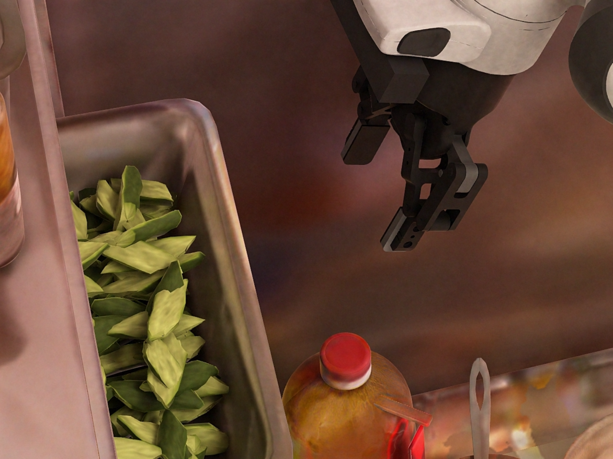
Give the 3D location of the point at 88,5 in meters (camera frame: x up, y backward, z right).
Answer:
(0.145, -1.605, -0.141)

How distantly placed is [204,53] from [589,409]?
51.3 cm

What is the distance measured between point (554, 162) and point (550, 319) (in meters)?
0.204

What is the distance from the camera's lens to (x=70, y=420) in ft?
4.077

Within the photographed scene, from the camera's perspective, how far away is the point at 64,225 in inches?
51.97

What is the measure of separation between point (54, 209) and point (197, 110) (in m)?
0.268

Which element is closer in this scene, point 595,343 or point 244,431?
point 244,431

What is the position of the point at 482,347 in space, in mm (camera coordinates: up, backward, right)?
(-96, -2010, 143)

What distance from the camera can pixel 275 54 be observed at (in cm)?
167.9

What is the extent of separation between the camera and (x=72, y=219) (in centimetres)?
132.4

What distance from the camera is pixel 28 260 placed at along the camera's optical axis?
1.305 m

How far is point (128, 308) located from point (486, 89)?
26.2 cm

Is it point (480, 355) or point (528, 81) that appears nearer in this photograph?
point (528, 81)

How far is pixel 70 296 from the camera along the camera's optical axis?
1.290 meters

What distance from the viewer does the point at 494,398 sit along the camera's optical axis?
1.966 metres

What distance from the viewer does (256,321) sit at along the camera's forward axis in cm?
147.6

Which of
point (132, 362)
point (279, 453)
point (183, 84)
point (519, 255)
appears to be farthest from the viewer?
point (519, 255)

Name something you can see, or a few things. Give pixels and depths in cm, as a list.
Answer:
- chopped green vegetables (172, 290): 151.3 cm
- ladle (476, 419): 182.4 cm
